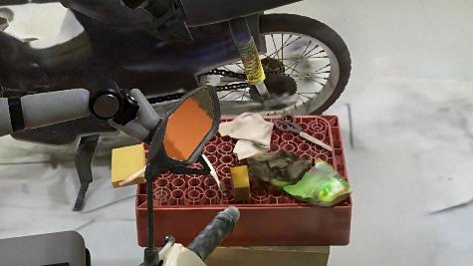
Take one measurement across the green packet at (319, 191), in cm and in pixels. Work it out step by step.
Actual span ≈ 9.4 cm
Endpoints: (305, 173), (331, 206)
Span in pixels = √((331 − 305)² + (206 − 173)²) = 42 px
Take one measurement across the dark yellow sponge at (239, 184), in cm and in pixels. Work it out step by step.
Actual span ≈ 7.5 cm
Endpoints: (238, 166), (241, 201)
Span in pixels = √((241 − 238)² + (201 − 166)²) = 35 px
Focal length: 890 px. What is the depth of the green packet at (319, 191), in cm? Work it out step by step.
Distance = focal length × actual span ÷ span in pixels = 890 × 9.4 ÷ 42 = 199.2 cm
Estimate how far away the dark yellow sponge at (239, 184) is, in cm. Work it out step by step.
Distance = focal length × actual span ÷ span in pixels = 890 × 7.5 ÷ 35 = 190.7 cm
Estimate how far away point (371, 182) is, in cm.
282.2
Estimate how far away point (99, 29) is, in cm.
252.3
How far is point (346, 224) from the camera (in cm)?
191.4
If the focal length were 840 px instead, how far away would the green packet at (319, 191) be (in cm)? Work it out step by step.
Distance = focal length × actual span ÷ span in pixels = 840 × 9.4 ÷ 42 = 188.0 cm
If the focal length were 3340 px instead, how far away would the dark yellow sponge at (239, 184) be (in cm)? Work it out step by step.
Distance = focal length × actual span ÷ span in pixels = 3340 × 7.5 ÷ 35 = 715.7 cm
